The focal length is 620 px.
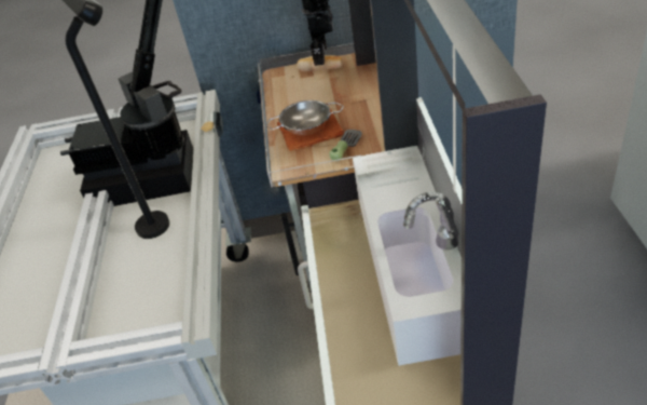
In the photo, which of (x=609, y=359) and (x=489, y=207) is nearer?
(x=489, y=207)

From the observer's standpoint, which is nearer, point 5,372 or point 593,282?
point 5,372

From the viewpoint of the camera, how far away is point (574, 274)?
4.769 feet

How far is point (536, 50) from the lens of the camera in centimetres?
221.9

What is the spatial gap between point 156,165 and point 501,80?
2.501 feet

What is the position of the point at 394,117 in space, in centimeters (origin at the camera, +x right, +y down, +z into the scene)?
(11.4, -13.7, 99.0)

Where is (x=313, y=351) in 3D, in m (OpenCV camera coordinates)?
(-0.023, 0.337, 1.398)

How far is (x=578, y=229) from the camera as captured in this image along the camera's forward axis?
5.106 feet

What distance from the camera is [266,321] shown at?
58.29 inches

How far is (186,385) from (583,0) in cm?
224.8

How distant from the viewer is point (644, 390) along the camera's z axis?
1.220m

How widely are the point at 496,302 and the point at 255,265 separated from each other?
1.089 m

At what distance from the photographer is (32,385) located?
854 mm

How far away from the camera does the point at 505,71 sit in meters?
0.508

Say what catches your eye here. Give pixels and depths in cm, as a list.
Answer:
- silver metal pan (302, 124): 115.1 cm
- spatula (335, 156): 105.2 cm

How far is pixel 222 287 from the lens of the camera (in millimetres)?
1581

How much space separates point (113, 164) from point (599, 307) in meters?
1.072

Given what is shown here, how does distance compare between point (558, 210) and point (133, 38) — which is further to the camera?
point (133, 38)
